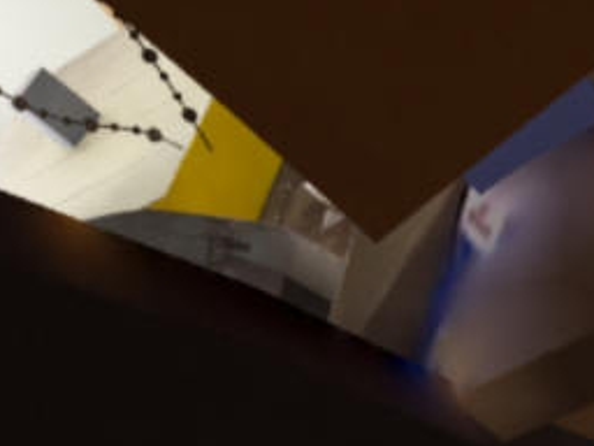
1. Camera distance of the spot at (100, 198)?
Approximately 69.9 cm.
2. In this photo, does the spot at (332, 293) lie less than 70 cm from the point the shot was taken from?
yes
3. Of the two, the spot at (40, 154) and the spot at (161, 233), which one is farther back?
The spot at (40, 154) is farther.
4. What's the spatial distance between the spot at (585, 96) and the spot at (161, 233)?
Around 17.5 cm.
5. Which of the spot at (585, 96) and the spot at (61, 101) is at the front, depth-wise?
Closer: the spot at (585, 96)
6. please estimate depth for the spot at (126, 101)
78.7 cm.
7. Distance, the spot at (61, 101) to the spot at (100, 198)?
Around 11.5 cm, point to point.
